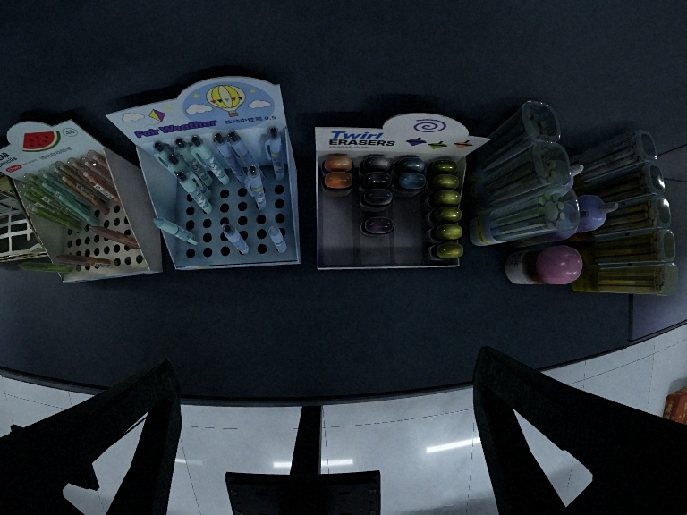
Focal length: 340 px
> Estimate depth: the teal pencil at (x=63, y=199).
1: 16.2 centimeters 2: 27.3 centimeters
2
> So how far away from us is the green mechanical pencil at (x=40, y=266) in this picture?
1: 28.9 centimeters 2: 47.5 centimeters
1
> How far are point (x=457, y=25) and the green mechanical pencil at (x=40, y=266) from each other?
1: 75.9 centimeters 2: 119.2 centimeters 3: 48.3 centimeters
3
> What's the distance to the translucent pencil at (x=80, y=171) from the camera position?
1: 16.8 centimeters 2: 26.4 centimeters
2
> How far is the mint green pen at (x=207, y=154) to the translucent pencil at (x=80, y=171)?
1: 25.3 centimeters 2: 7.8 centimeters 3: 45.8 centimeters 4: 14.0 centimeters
4
